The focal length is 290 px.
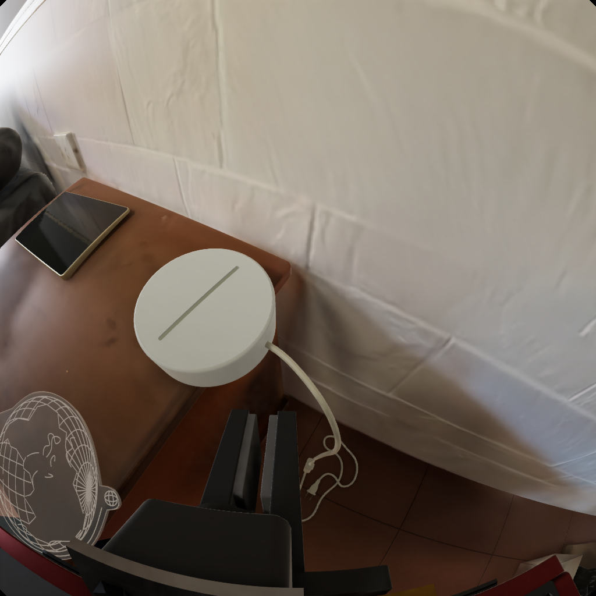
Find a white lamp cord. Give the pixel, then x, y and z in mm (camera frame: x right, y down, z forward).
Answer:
(323, 403), at (16, 69, 178)

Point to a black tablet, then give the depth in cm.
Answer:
(67, 238), 27.0 cm

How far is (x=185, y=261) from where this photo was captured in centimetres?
21.1

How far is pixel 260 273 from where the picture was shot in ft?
0.67

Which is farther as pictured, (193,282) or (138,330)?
(193,282)

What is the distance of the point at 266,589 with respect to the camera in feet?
0.06

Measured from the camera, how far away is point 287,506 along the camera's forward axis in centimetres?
6.2

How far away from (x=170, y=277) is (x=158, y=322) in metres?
0.04

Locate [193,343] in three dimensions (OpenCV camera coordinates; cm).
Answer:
(-6.5, 2.9, 17.0)

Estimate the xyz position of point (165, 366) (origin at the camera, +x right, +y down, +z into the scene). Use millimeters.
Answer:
(-82, 42, 161)

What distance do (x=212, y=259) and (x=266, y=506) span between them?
17.8cm

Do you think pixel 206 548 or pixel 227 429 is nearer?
pixel 206 548

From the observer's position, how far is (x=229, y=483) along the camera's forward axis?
69 millimetres

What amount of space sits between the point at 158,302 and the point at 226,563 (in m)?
0.19

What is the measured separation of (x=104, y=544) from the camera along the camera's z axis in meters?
0.38

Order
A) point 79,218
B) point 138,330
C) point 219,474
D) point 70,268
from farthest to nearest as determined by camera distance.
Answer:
point 79,218 → point 70,268 → point 138,330 → point 219,474

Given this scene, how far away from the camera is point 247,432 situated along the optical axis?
9.1 centimetres

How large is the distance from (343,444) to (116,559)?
0.68 meters

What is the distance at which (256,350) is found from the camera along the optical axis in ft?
0.59
